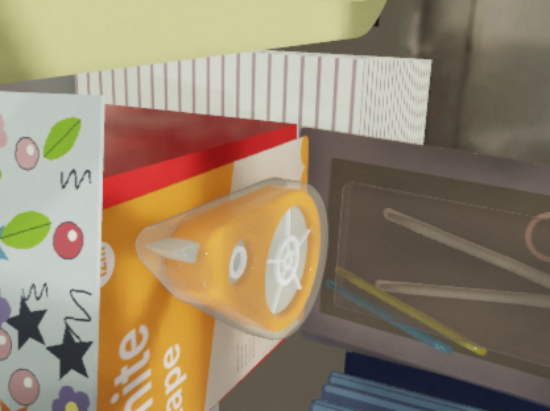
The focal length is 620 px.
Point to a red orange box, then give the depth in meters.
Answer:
(183, 146), 0.233 meters

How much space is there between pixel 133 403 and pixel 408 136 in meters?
0.259

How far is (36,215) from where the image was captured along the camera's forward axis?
13.7 cm

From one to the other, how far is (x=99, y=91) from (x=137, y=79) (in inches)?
1.18

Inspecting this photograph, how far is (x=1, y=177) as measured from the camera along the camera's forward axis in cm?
14.0

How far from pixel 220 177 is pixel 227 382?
0.091m

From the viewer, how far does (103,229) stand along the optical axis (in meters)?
0.184

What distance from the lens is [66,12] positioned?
7.6 cm

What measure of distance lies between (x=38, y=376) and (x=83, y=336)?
0.71 inches

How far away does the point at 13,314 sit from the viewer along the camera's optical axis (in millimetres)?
145

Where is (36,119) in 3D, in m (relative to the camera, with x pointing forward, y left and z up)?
(0.133, 0.049, 0.018)

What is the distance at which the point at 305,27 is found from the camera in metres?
0.133

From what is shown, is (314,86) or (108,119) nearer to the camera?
(108,119)

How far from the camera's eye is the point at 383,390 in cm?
33.8

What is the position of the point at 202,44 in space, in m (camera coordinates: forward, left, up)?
(0.101, 0.011, 0.025)

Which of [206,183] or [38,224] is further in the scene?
[206,183]

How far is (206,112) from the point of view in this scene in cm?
35.4

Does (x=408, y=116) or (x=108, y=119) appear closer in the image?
(x=108, y=119)
